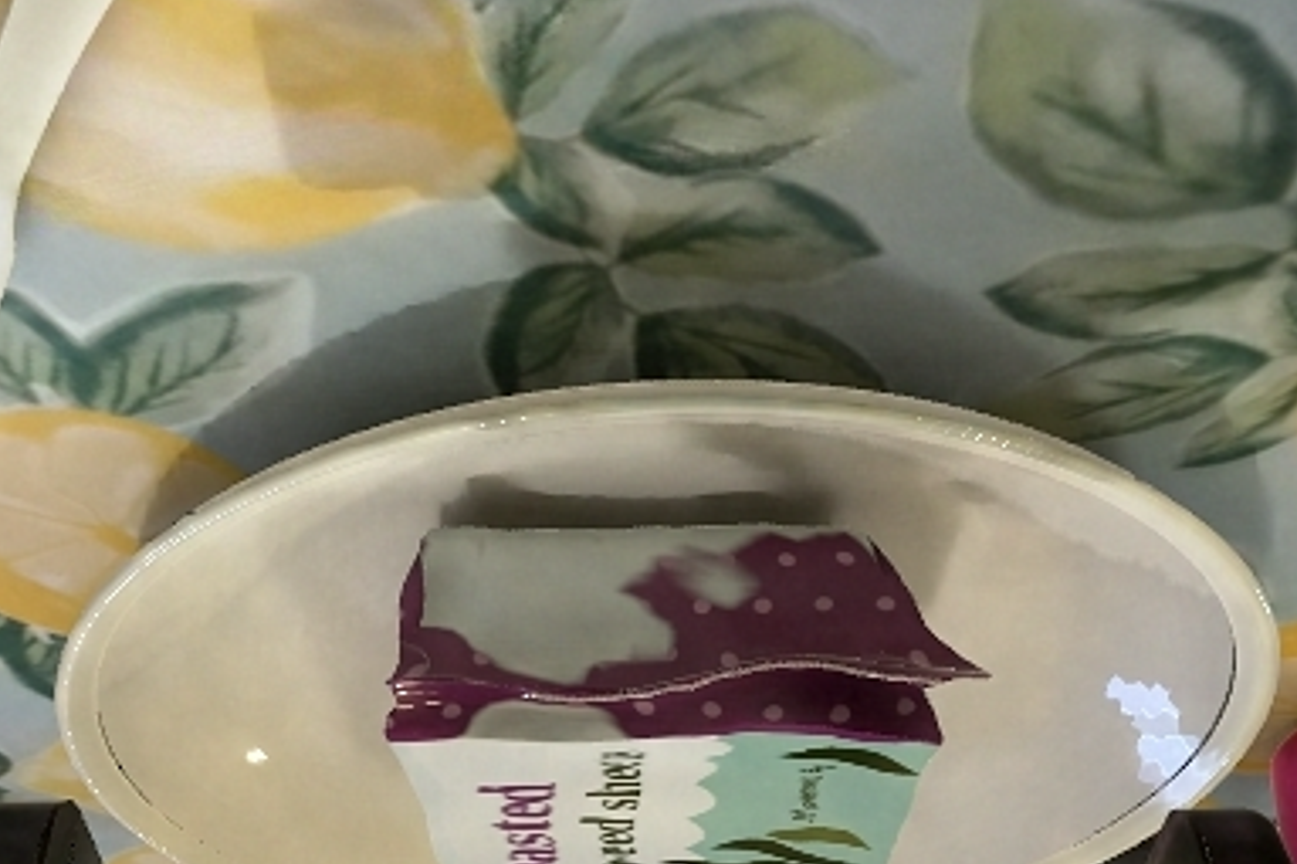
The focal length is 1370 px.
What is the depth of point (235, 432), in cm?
22.9
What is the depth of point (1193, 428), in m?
0.23
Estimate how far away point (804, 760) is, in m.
0.21
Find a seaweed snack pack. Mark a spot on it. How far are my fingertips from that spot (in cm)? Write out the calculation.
Where the fingertips would meet: pixel (614, 724), depth ≈ 12.2 cm
Seaweed snack pack: pixel (685, 675), depth ≈ 20.7 cm
Forward = object depth − fingertip depth = 20.7 − 12.2 = 8.5 cm
Right of the fingertips ≈ 1.3 cm
Down from the fingertips ≈ 1.6 cm
Total distance = √(forward² + right² + down²) = √(8.5² + 1.3² + 1.6²) = 8.7 cm
